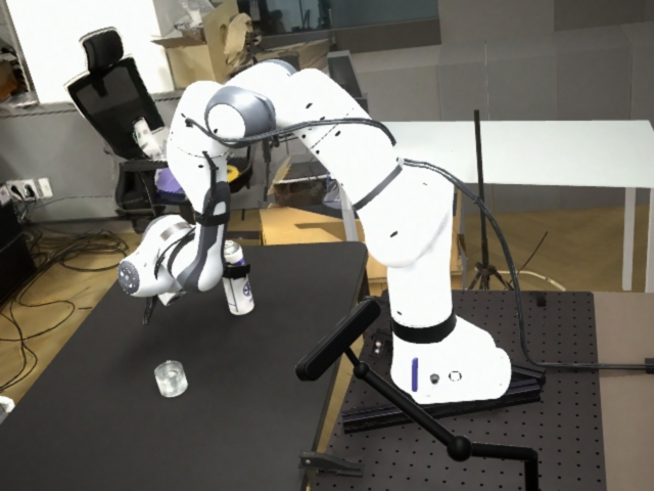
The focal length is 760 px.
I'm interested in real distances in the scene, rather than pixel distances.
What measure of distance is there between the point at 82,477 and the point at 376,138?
0.824m

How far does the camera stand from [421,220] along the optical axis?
119.1cm

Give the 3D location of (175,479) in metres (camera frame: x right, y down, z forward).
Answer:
(-0.273, 0.420, 1.368)

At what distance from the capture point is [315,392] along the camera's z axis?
152.8 centimetres

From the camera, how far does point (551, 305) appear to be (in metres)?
1.636

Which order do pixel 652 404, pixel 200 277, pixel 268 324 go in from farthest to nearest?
pixel 268 324
pixel 200 277
pixel 652 404

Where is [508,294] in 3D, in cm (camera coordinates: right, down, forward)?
(40.5, 10.8, 169.9)

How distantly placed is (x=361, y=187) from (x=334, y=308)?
2.045ft

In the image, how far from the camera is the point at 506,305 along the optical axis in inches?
65.41

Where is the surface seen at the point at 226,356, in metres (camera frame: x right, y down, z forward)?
(-0.223, 0.246, 1.686)

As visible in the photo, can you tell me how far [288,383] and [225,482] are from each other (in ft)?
0.922

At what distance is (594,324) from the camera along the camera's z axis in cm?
155.4

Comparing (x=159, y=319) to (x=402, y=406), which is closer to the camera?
(x=402, y=406)

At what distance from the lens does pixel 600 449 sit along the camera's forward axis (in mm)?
1257

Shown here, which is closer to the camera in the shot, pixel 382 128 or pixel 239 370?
pixel 382 128

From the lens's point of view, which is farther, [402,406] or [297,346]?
[297,346]

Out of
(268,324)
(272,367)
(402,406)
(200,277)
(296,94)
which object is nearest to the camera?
(402,406)

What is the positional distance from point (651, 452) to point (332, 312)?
765 millimetres

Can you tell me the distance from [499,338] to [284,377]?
45.1 cm

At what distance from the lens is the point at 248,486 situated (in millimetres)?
1325

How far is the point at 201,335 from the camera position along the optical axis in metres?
1.779

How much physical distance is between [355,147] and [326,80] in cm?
12.0

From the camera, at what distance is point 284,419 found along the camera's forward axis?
1467 mm
